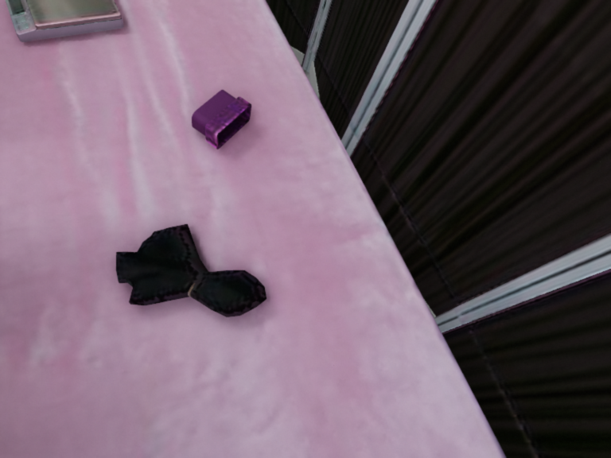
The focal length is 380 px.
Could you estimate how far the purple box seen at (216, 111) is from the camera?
46.0 cm
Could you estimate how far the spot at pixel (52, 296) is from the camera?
36.2 cm
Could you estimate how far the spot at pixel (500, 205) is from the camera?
82.1 cm
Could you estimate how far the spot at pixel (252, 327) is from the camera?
38.9 cm
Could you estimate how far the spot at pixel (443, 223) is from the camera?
98.5 cm
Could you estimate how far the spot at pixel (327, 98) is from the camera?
137.0 cm
